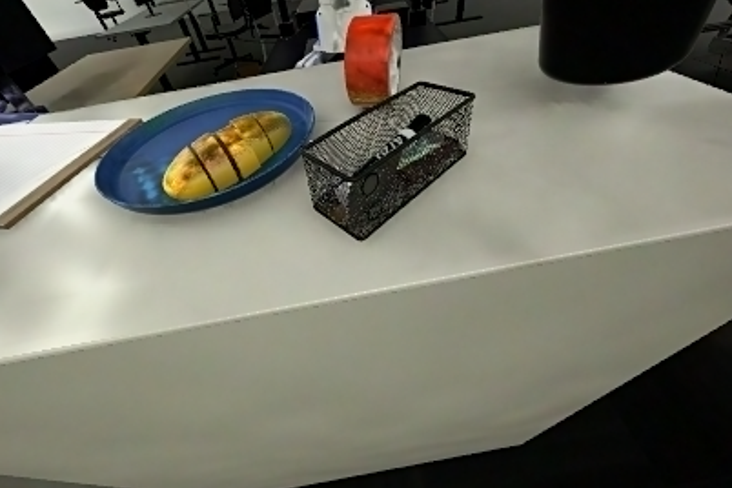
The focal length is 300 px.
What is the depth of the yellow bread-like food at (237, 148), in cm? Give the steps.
Real span ≈ 14.5 cm
Opposite edges: (163, 188), (289, 122)
Apparent span = √((289 − 163)² + (188 − 122)²) = 142 px
Depth = focal length × real span ÷ apparent span = 300 × 14.5 ÷ 142 = 30.6 cm
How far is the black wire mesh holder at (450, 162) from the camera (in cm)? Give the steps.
Real span ≈ 16.5 cm
Opposite edges: (315, 209), (457, 89)
Apparent span = √((457 − 315)² + (209 − 89)²) = 186 px
Depth = focal length × real span ÷ apparent span = 300 × 16.5 ÷ 186 = 26.6 cm
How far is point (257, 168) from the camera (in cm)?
30.7
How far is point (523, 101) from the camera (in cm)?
35.1
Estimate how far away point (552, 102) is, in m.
0.340
